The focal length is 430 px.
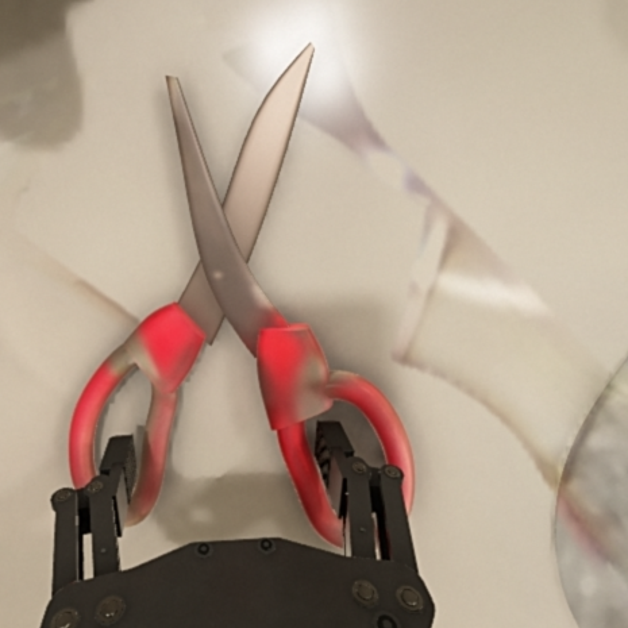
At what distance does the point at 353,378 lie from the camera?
0.553ft

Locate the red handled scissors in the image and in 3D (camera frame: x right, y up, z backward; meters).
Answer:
(300, 368), at (-0.015, -0.018, -0.162)

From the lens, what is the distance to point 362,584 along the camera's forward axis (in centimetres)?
11.4

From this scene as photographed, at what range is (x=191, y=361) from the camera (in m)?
0.160

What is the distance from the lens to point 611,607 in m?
0.211

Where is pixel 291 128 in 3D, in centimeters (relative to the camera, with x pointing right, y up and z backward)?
(-1.7, 6.7, -14.8)

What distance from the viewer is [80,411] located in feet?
0.527

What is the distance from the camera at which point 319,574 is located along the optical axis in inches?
4.46

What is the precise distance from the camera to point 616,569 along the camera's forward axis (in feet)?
0.676

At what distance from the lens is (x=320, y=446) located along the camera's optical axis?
0.554 ft

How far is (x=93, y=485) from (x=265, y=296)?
3.39 inches

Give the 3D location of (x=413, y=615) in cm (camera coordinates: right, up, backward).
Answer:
(1.5, -6.6, -11.0)
